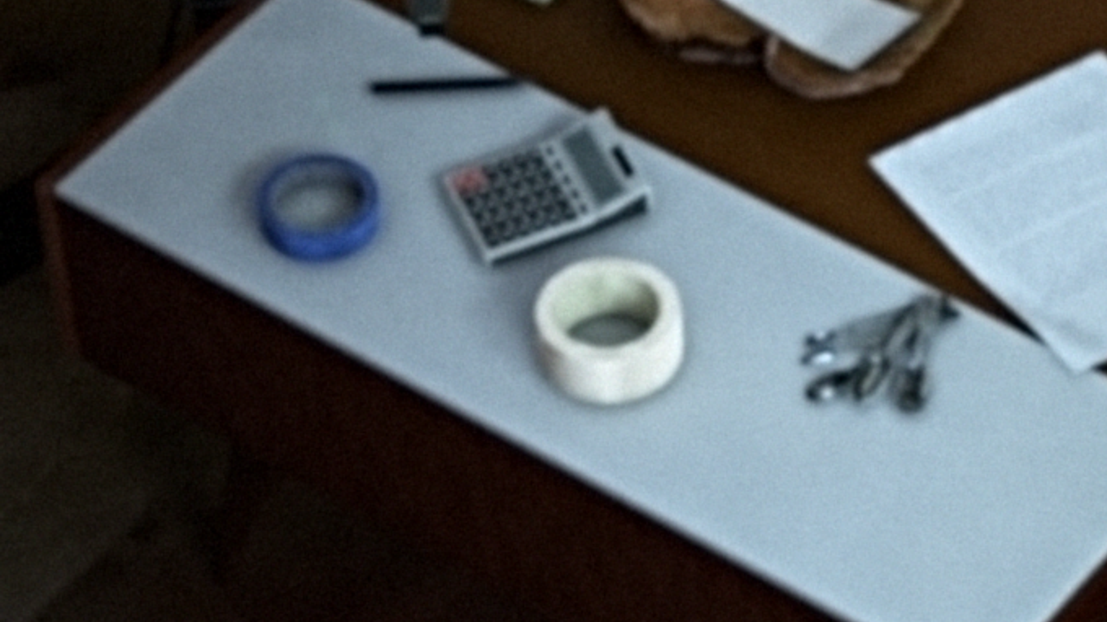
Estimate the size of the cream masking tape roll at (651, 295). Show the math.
Physical size ≈ 10.5 cm
Opposite edges: (537, 333), (680, 326)
Size in pixels = √((680 − 537)² + (333 − 326)²) = 143 px
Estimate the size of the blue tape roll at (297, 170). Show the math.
Physical size ≈ 9.3 cm
Opposite edges: (257, 208), (380, 208)
Size in pixels = 380 − 257 = 123 px
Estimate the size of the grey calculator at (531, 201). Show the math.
Physical size ≈ 13.9 cm
Opposite edges: (465, 229), (633, 158)
Size in pixels = √((633 − 465)² + (229 − 158)²) = 182 px
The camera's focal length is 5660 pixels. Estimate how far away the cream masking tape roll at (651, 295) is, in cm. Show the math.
Depth = focal length × physical size ÷ size in pixels = 5660 × 10.5 ÷ 143 = 415.6 cm
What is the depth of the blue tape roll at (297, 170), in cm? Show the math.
Depth = focal length × physical size ÷ size in pixels = 5660 × 9.3 ÷ 123 = 428.0 cm
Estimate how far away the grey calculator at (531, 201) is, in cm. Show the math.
Depth = focal length × physical size ÷ size in pixels = 5660 × 13.9 ÷ 182 = 432.3 cm
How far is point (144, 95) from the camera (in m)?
4.404
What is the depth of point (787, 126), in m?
4.378
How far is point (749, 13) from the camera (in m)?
4.447
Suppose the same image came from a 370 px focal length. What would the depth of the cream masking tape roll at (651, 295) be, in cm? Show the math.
Depth = focal length × physical size ÷ size in pixels = 370 × 10.5 ÷ 143 = 27.2 cm
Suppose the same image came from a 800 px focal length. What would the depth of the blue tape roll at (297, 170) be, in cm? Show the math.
Depth = focal length × physical size ÷ size in pixels = 800 × 9.3 ÷ 123 = 60.5 cm
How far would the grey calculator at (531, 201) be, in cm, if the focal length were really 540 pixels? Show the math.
Depth = focal length × physical size ÷ size in pixels = 540 × 13.9 ÷ 182 = 41.2 cm
